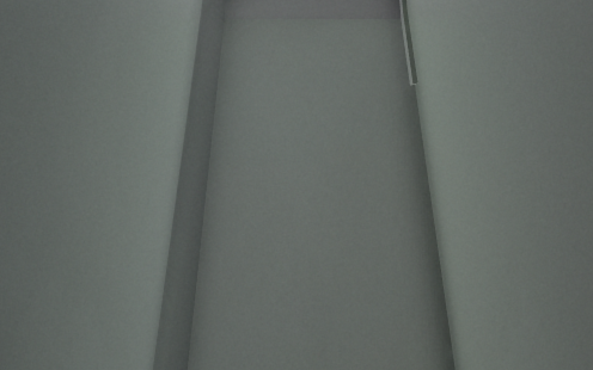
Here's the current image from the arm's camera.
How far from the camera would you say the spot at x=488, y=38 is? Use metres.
0.193 m
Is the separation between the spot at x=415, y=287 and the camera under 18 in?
yes
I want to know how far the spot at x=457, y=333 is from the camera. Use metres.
0.232 m
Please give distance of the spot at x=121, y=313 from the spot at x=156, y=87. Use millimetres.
71 mm
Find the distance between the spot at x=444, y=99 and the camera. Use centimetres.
25.3 cm
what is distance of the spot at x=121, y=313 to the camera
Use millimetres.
181 mm
